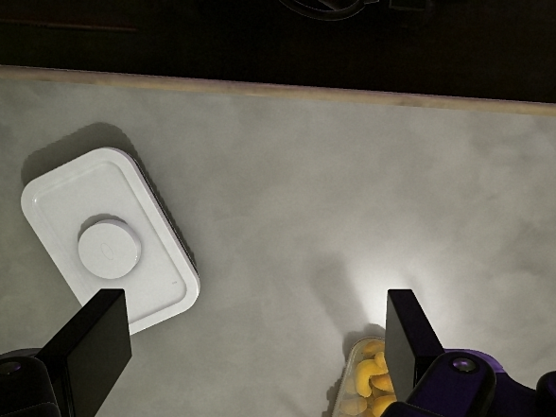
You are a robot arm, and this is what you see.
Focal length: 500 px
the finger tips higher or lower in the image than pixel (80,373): Higher
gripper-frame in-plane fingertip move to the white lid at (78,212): Left by 18.0 centimetres and down by 4.3 centimetres
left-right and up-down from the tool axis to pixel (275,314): Left by 1.4 centimetres and down by 15.4 centimetres
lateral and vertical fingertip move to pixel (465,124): Right by 15.6 centimetres and up by 2.8 centimetres
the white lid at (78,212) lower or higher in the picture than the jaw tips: Higher
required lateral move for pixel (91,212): Left
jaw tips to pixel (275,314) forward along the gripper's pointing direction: 30.5 centimetres
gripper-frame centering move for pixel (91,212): Left by 16.9 centimetres and down by 4.3 centimetres
